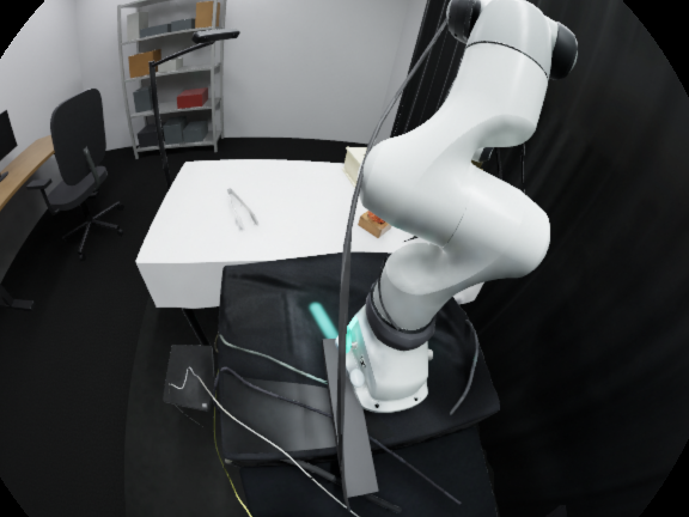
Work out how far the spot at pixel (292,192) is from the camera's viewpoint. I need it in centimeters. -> 95.7cm
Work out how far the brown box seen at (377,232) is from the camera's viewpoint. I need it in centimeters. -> 84.7cm
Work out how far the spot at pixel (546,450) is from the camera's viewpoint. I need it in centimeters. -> 70.5cm
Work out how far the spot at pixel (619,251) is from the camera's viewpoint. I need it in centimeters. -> 55.8cm
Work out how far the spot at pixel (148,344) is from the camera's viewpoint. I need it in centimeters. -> 112.5cm
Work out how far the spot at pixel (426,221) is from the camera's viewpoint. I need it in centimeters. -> 27.5cm
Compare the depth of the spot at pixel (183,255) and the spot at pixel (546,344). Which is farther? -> the spot at pixel (546,344)
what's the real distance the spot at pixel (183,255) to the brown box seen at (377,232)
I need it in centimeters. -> 58.6cm
